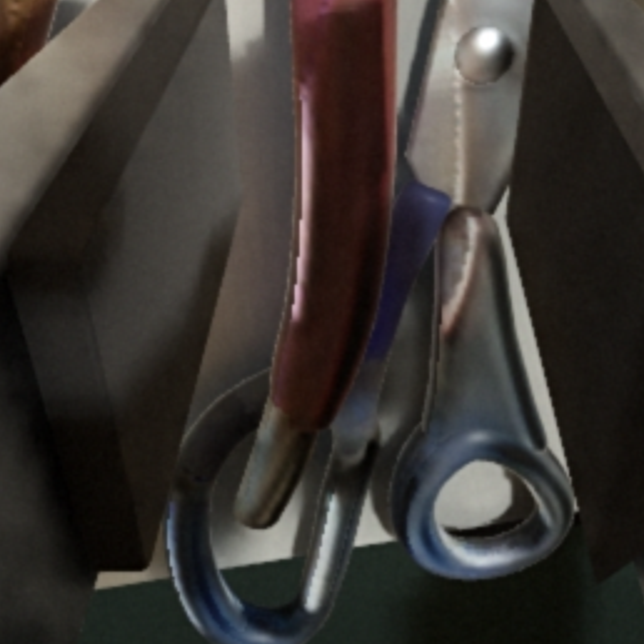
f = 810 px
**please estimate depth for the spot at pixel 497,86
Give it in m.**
0.117 m

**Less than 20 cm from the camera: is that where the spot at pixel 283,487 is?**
yep

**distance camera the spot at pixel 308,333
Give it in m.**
0.127 m

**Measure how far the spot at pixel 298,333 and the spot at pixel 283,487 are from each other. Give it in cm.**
3.2 cm

